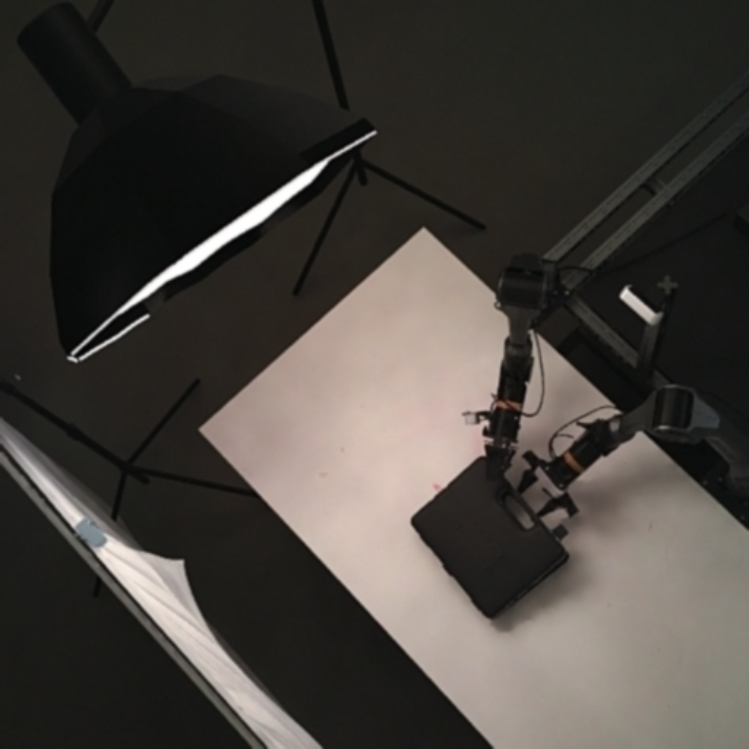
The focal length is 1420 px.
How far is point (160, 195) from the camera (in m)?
1.98
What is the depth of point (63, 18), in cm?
220.1
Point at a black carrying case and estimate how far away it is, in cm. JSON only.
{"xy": [449, 520], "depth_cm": 293.4}
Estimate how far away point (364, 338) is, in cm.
317.0
